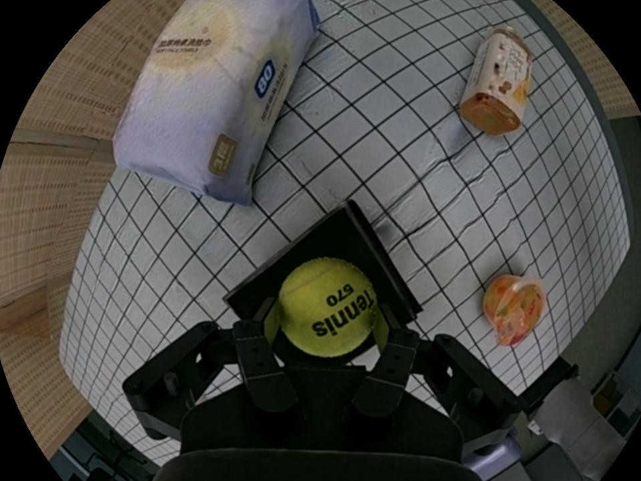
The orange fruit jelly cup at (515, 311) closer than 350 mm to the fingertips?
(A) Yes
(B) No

A

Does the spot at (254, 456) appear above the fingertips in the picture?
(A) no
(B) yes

A

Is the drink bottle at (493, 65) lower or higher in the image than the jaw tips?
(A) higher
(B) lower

A

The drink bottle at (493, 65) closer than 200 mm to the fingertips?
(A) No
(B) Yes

A

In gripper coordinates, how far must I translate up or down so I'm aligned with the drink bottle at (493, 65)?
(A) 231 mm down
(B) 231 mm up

B

